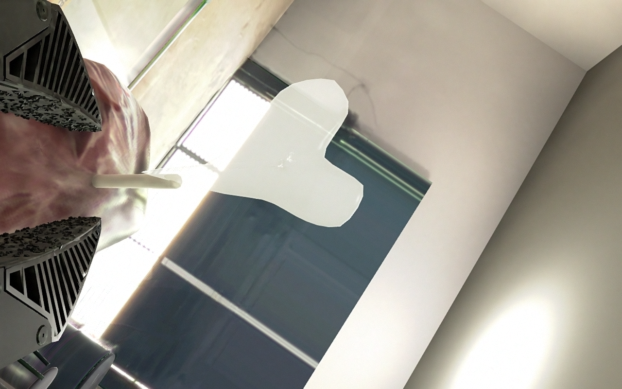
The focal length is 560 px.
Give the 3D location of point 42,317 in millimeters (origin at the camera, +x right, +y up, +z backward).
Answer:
(-71, -32, -147)

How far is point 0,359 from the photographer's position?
130mm

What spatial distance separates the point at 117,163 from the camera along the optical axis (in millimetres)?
268

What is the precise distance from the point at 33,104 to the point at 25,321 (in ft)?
0.201

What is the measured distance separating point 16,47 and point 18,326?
6.8 centimetres

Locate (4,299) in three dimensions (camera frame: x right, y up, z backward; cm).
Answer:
(-7.2, -2.5, -13.1)

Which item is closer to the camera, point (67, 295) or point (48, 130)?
point (67, 295)

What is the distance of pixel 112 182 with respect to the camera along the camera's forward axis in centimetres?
24.1

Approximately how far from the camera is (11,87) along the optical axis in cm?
13.6

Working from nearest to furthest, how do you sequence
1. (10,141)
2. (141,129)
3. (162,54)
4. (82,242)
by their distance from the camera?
(82,242), (10,141), (141,129), (162,54)

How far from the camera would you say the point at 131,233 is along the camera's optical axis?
0.302 meters

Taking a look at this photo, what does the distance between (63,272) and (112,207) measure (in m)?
0.110

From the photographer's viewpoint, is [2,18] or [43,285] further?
[43,285]

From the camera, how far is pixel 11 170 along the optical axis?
21.8cm

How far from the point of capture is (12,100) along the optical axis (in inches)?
6.06

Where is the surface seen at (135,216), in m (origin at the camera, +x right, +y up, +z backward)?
(-0.092, -0.012, -0.293)

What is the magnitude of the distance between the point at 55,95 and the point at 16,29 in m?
0.023

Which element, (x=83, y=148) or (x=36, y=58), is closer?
(x=36, y=58)

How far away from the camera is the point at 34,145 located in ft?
0.734

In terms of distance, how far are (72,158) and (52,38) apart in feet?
0.324

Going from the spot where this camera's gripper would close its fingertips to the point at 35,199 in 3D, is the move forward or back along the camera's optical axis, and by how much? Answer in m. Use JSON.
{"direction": "forward", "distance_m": 0.030}

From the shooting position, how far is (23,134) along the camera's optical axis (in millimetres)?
220

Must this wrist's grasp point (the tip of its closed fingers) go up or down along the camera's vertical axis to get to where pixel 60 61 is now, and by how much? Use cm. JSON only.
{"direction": "up", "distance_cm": 2.9}

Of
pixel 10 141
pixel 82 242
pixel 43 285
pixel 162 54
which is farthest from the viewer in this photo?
pixel 162 54

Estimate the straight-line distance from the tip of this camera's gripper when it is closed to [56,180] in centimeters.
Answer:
4.4

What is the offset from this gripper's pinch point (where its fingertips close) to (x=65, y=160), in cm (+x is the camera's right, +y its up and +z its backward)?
(-2.4, 0.7, -3.7)

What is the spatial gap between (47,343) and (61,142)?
10.9 cm
